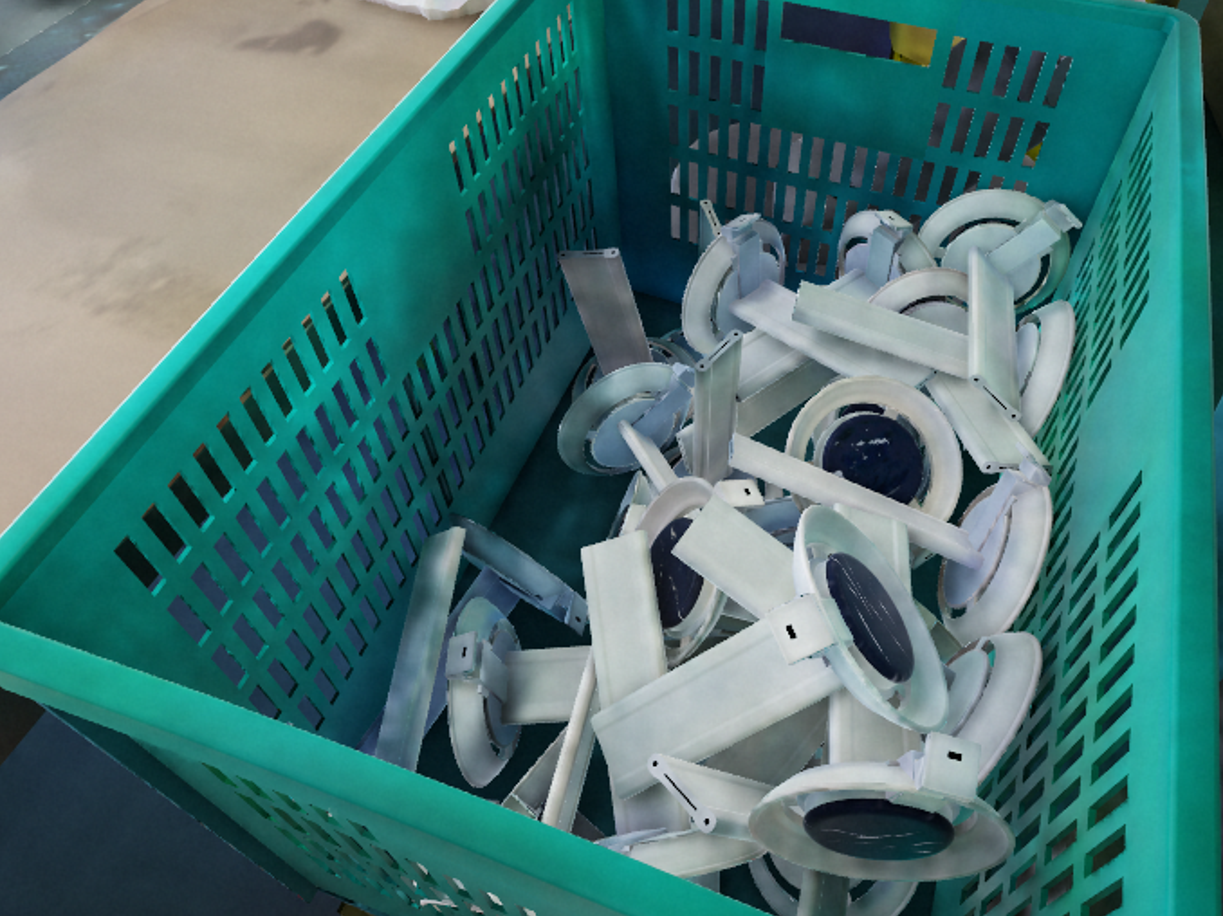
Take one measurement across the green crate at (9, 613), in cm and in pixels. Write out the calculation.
Physical span ≈ 49.8 cm
Edge pixels: (88, 439), (1215, 439)
Apparent span = 1215 - 88 = 1127 px
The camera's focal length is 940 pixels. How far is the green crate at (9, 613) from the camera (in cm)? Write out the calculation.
Distance from the camera = focal length · physical span / apparent span = 940 · 49.8 / 1127 = 41.5 cm
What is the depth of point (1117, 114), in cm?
72.0
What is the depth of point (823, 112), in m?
0.802
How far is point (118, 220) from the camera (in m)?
0.646
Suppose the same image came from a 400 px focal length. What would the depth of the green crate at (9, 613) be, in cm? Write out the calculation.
Distance from the camera = focal length · physical span / apparent span = 400 · 49.8 / 1127 = 17.7 cm
